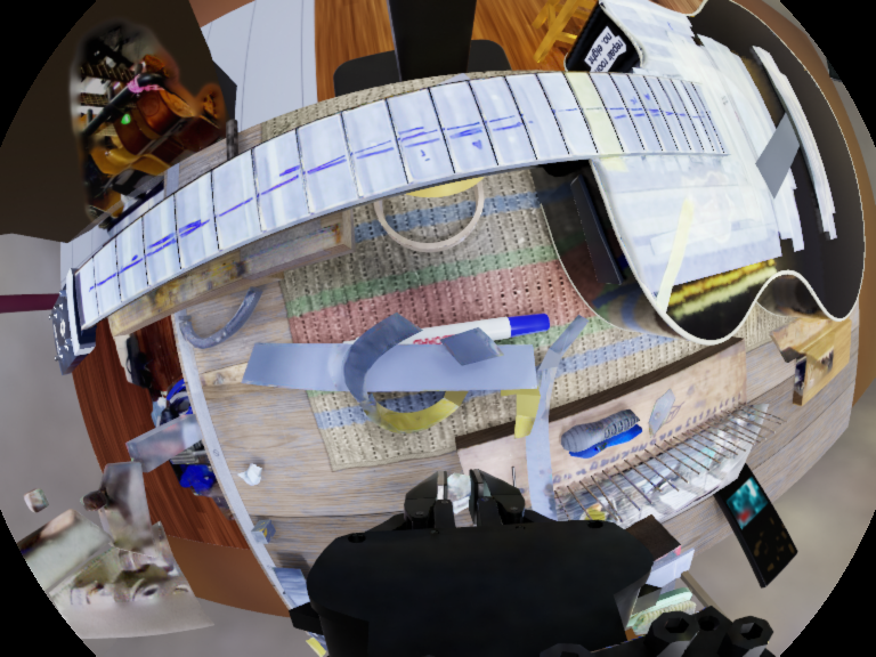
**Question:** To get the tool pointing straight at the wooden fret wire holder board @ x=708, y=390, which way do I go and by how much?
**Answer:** 237mm to the right, then 38mm up.

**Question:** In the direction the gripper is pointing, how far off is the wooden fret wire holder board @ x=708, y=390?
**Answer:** About 52mm.

